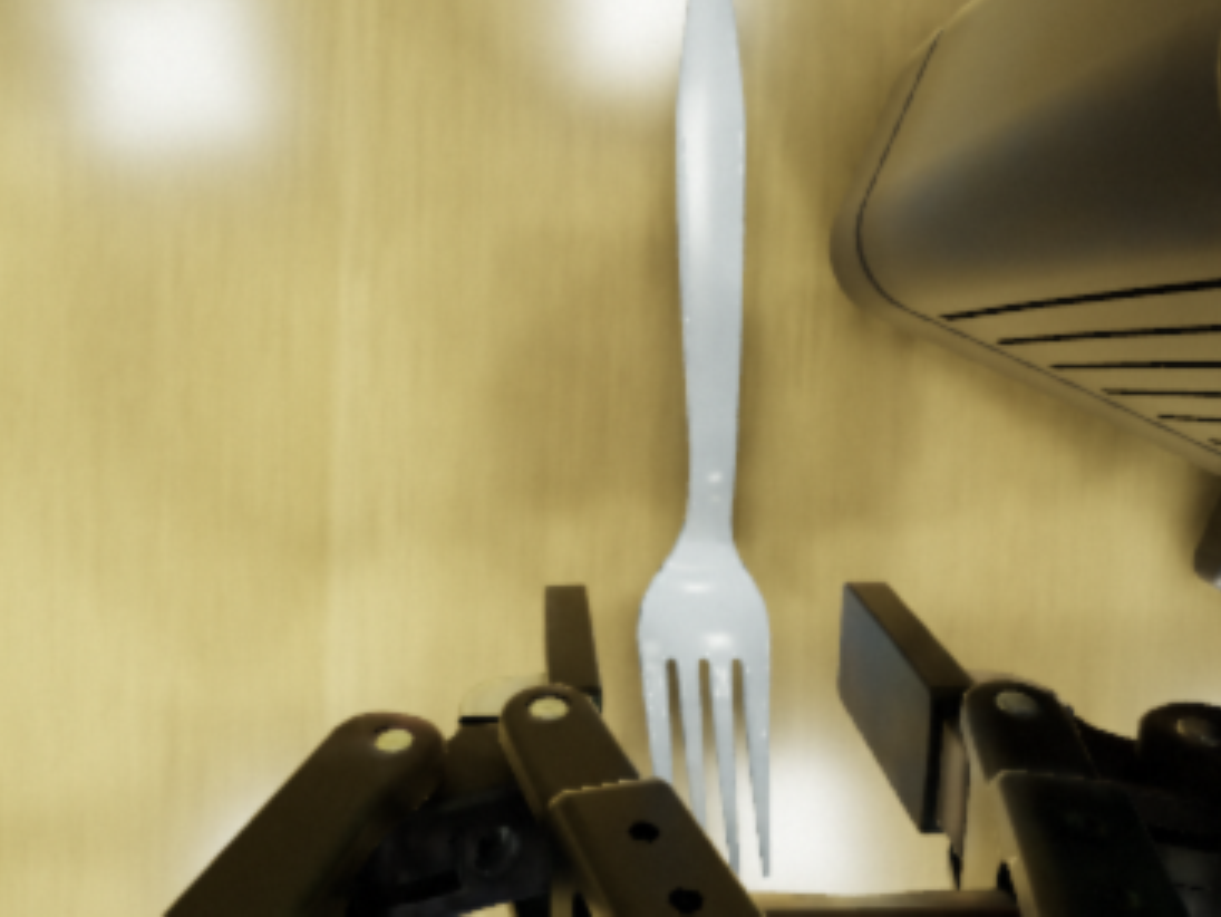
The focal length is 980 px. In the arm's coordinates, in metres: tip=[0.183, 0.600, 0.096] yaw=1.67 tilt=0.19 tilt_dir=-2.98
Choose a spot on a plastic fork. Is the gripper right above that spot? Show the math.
Plastic fork: pixel (694, 577)
Going straight down, the gripper lands at: (691, 596)
Gap right in the image ~ 0.000 m
Gap up in the image ~ 0.004 m
Image right, in the arm's axes = (cos(yaw), sin(yaw)) = (cos(1.67), sin(1.67)) = (-0.099, 0.995)
Image up, in the arm's axes = (-sin(yaw), cos(yaw)) = (-0.995, -0.099)
Move = gap right * image right + gap up * image up = 0.000 * (-0.099, 0.995) + 0.004 * (-0.995, -0.099) = (-0.004, 0.000) m
New position = tip + move = (0.183, 0.600) + (-0.004, 0.000) = (0.179, 0.600) m
Length of the move = sqrt((-0.004)**2 + 0.000**2) = 0.004 m
Lined up (within 0.02 m)? 0.004 < 0.02, so yes
